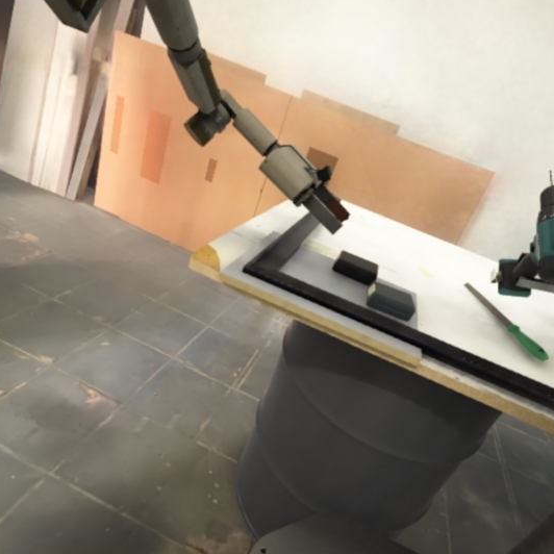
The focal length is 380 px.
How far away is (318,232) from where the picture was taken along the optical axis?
37.52 inches

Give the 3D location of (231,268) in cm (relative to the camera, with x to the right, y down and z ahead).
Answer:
(-7.2, -1.4, 61.3)

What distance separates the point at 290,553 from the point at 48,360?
1.157 meters

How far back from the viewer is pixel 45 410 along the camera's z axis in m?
1.244

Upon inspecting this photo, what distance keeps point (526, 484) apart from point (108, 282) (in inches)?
85.36

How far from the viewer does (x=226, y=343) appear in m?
1.810

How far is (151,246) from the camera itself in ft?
8.048

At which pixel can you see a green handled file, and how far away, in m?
(532, 346), 0.680 m

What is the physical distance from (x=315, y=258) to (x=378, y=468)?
478 millimetres

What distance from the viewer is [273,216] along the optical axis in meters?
0.962

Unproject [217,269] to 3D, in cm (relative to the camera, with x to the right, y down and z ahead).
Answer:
(-9.8, -1.2, 62.6)

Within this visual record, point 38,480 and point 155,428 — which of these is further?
point 155,428

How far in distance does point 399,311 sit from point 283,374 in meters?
0.418

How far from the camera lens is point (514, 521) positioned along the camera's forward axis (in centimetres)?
135.3

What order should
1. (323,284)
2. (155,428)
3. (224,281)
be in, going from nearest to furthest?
(224,281)
(323,284)
(155,428)

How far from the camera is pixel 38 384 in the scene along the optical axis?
132.4 centimetres

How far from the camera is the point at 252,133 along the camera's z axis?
70.9 cm

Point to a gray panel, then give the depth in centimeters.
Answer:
(337, 321), 56.2 centimeters

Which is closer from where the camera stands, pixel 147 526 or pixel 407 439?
pixel 407 439
